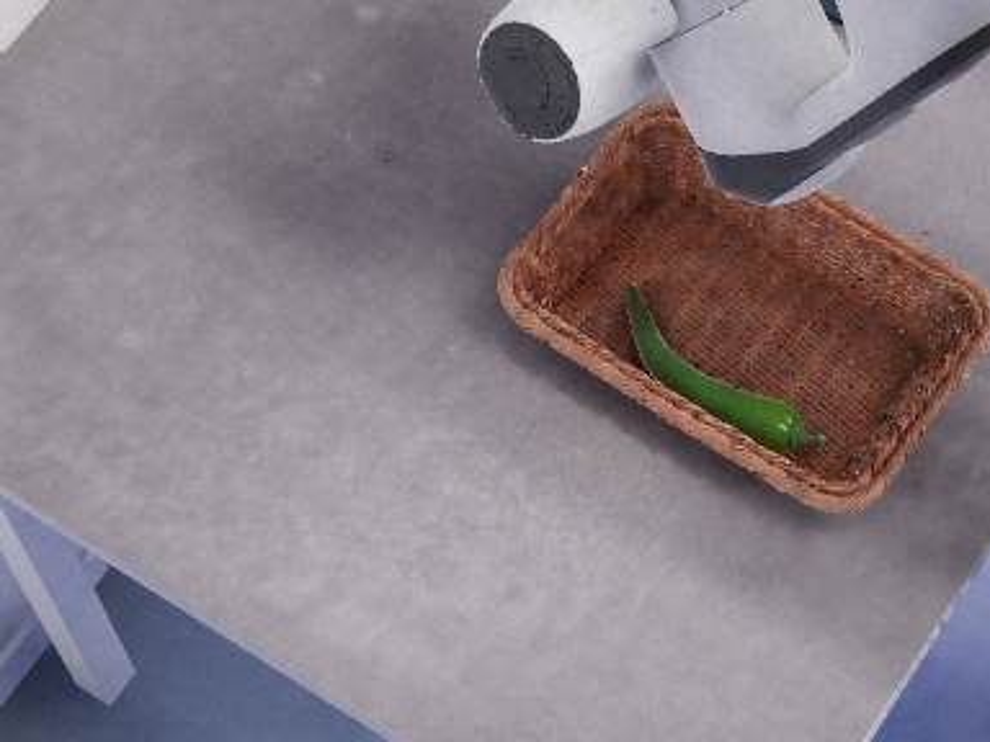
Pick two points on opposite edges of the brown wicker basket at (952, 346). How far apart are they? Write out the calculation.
Actual size ~ 29.1 cm
Edges: (562, 193), (935, 419)
Size in pixels = sqrt((935 - 562)**2 + (419 - 193)**2) = 436 px
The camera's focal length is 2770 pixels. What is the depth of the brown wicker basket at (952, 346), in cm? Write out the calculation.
Distance from the camera = focal length * actual size / size in pixels = 2770 * 29.1 / 436 = 184.9 cm
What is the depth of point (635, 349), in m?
1.84
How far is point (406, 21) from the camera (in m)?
1.97
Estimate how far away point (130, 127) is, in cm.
192.9
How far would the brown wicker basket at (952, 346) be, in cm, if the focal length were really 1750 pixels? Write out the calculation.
Distance from the camera = focal length * actual size / size in pixels = 1750 * 29.1 / 436 = 116.8 cm
